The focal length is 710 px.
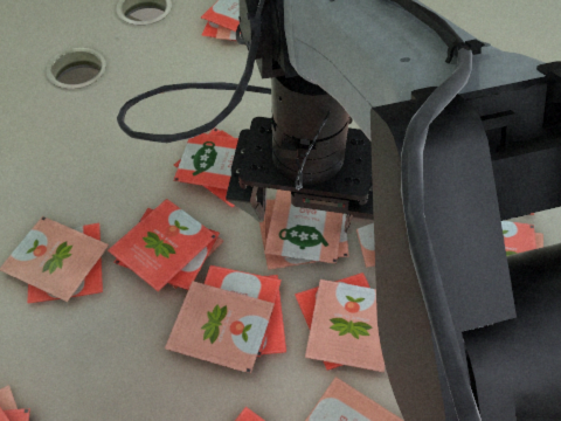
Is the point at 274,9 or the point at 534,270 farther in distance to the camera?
the point at 274,9

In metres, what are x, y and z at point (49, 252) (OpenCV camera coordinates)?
(-0.209, 0.037, 0.638)

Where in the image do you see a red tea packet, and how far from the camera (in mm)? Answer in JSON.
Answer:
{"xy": [94, 281], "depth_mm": 630}

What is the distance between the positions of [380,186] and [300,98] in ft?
0.774

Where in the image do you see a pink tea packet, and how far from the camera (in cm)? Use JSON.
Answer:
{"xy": [63, 268], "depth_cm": 62.9}

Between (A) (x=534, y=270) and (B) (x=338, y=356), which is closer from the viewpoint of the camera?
(A) (x=534, y=270)

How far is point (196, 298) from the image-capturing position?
0.607 meters

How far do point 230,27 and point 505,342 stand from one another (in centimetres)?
64.7

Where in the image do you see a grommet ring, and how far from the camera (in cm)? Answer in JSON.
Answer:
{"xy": [82, 59], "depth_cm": 81.8}

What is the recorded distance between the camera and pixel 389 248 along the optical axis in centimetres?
24.8

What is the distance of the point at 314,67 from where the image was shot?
37.7 centimetres

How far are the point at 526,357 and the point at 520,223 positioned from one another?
0.455 metres

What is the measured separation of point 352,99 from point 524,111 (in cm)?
9.9

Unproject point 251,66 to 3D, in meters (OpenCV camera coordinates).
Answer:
(-0.017, -0.088, 0.431)

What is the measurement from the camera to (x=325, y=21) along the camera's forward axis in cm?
34.7

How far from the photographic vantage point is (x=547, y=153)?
250 mm

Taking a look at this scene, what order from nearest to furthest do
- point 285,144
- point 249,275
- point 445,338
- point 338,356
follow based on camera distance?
point 445,338 < point 285,144 < point 338,356 < point 249,275

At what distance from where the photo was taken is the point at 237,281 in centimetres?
62.3

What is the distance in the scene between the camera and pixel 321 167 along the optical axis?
535mm

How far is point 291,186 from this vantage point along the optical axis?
551 mm
